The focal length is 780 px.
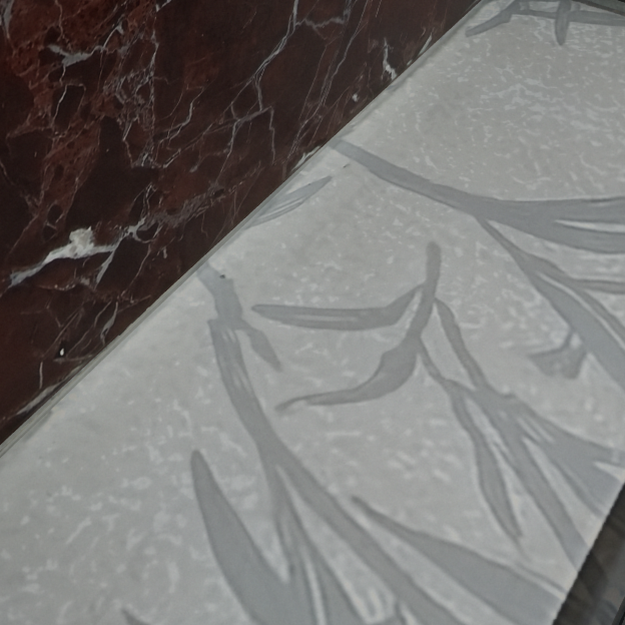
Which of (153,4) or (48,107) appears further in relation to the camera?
(153,4)

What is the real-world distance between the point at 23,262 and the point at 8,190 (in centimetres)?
5.0

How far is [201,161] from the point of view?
0.547 m

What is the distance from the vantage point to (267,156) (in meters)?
0.621

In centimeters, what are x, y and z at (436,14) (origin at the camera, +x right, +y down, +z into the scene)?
(12.1, -29.3, 77.0)

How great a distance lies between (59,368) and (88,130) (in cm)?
16.7

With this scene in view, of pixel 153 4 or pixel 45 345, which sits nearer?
pixel 153 4

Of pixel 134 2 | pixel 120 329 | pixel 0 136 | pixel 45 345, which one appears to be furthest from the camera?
pixel 120 329

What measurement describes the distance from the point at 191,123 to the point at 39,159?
0.128 m

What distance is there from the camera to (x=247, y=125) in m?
0.575

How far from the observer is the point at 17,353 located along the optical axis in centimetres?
47.4

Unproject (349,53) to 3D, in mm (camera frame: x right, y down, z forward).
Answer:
(31, -218, 656)

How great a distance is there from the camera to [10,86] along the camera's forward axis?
0.378 m

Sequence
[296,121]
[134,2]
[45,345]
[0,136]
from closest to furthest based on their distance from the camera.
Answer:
[0,136] < [134,2] < [45,345] < [296,121]

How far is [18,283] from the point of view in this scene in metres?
0.447

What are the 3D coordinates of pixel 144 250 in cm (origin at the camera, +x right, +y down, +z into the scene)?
(-11.6, -4.3, 53.8)

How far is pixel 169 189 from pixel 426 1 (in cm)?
35.8

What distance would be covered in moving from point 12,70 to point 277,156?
286 millimetres

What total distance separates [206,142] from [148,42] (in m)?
0.104

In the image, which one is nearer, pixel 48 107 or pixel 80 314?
pixel 48 107

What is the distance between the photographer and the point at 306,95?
62.9 cm

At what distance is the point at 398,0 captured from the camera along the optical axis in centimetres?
68.7

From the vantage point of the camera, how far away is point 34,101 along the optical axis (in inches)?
15.55
